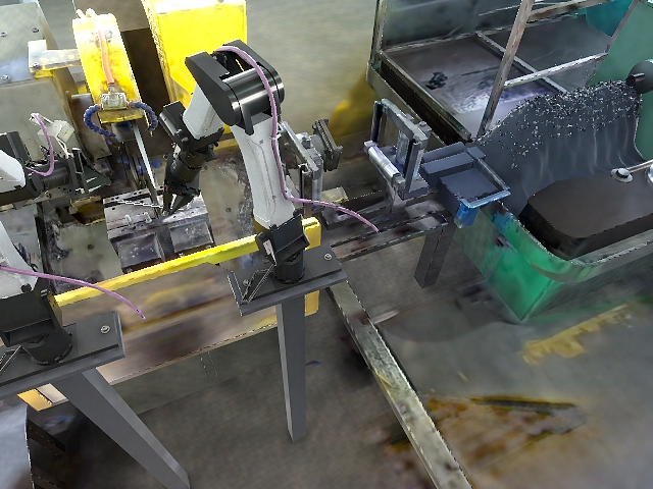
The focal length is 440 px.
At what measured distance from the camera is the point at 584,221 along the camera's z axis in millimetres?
1588

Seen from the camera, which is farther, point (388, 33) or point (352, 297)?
point (388, 33)

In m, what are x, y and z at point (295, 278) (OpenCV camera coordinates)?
(-0.062, 0.068, 0.875)

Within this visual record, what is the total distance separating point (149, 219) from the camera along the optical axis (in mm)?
1088

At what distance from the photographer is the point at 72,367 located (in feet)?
2.499

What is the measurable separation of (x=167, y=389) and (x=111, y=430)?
66.4 centimetres

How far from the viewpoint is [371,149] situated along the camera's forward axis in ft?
4.899

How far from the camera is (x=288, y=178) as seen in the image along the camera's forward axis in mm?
1458

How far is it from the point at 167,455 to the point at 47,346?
2.556 ft

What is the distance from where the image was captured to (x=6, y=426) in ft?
4.432

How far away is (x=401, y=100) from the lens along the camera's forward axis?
2.128m

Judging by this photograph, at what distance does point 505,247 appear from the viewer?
1.972 m

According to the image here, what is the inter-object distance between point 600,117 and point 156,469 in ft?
6.455

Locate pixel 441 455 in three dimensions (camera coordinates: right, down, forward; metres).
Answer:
(0.412, 0.760, 1.584)

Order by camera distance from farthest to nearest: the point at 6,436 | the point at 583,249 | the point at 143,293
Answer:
the point at 583,249
the point at 6,436
the point at 143,293

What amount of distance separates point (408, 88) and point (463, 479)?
1.716 meters

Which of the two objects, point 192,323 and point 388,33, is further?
point 388,33
